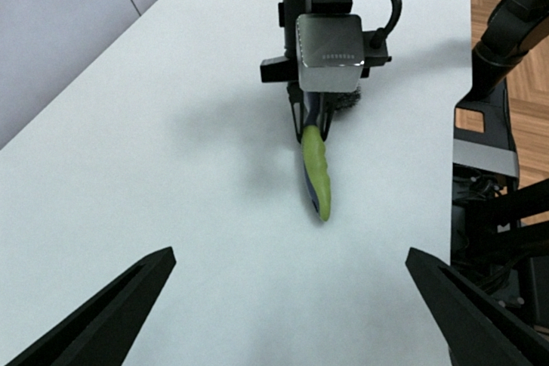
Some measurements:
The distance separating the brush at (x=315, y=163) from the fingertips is one hundred sixty-five millimetres.
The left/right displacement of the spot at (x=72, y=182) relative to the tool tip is two hundred seventy millimetres to the left.
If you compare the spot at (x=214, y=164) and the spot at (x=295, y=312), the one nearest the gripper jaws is the spot at (x=295, y=312).
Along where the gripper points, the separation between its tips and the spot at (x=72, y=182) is one hundred seventy-three millimetres.
